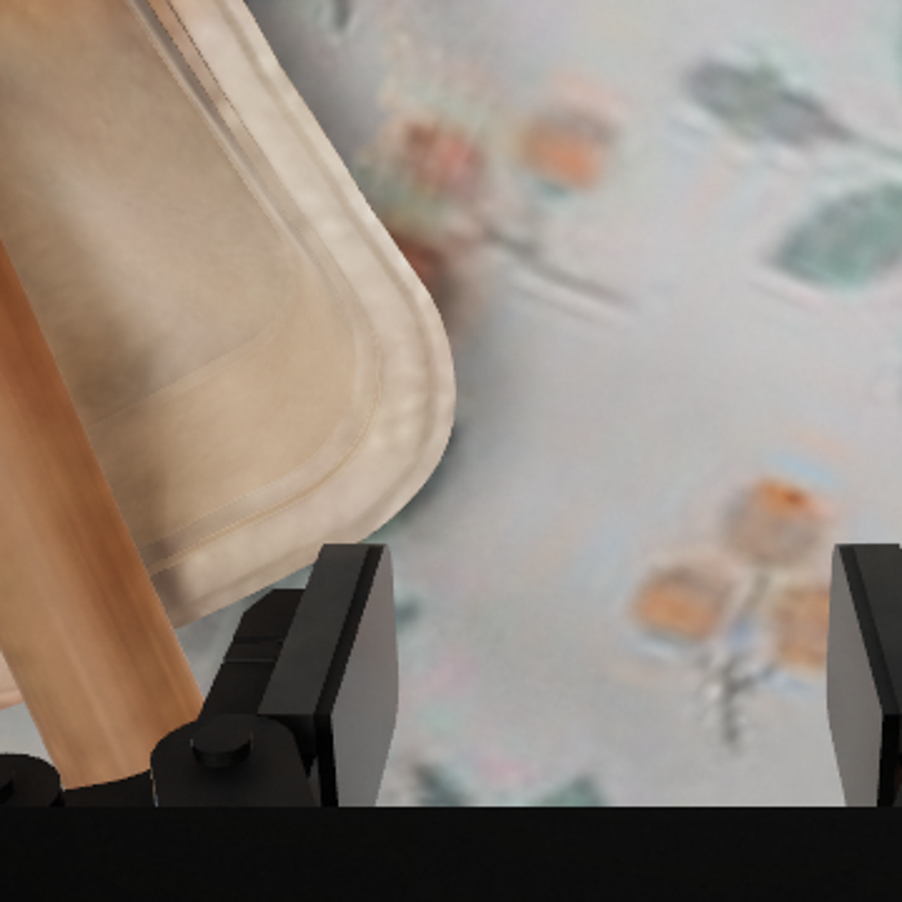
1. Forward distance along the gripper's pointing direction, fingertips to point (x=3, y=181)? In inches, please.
Approx. 5.3 inches.
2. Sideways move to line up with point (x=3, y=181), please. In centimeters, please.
Looks like 10.7 centimeters left.
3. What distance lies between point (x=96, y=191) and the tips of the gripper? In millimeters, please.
163 millimeters in a straight line.
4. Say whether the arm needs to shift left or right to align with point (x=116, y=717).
The answer is left.
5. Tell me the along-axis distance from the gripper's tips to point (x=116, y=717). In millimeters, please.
70 millimeters.
